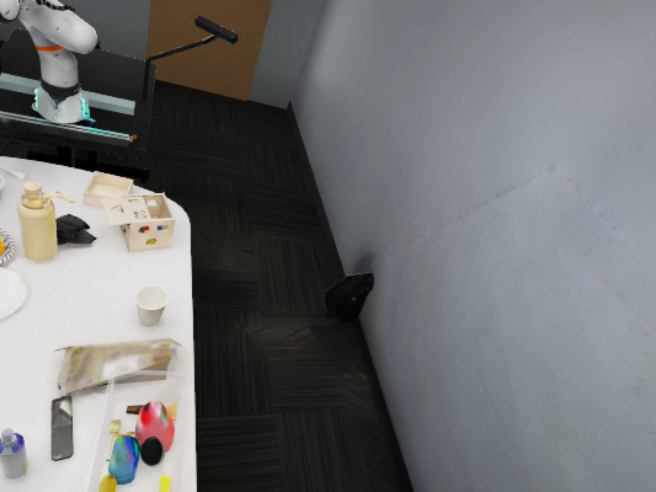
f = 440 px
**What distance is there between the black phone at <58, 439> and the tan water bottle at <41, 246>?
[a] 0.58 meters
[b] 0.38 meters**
a

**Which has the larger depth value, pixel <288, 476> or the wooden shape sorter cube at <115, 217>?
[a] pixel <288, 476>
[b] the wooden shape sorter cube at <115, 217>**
a

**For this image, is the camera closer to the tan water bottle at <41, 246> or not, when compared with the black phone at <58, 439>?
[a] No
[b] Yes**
a

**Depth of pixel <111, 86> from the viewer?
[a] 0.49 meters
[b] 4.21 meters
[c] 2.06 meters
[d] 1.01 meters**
c

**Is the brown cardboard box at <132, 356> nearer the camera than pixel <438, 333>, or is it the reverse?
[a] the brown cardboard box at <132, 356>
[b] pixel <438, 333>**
a

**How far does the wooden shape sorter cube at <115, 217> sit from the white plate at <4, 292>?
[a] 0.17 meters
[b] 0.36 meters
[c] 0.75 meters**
b

